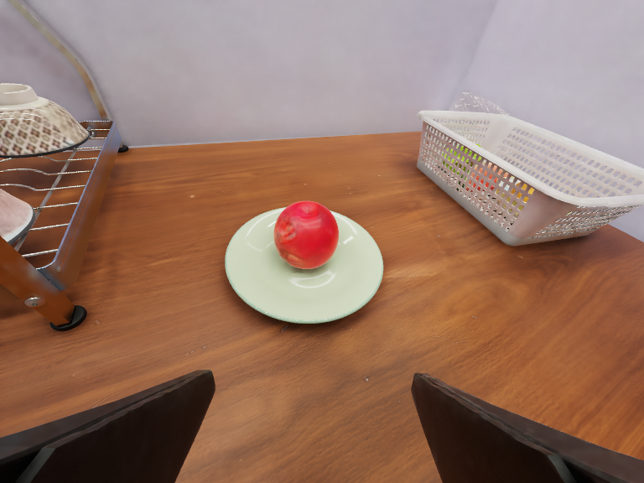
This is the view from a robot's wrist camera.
- estimated depth of the white plastic basket located at (x=553, y=202): 299 millimetres
- estimated depth of the metal dish rack located at (x=38, y=286): 187 millimetres
- the red round fruit located at (x=309, y=235) depth estimate: 245 millimetres
- range to the surface at (x=194, y=407): 90 millimetres
- depth diff the surface at (x=431, y=216) - the surface at (x=515, y=383): 191 millimetres
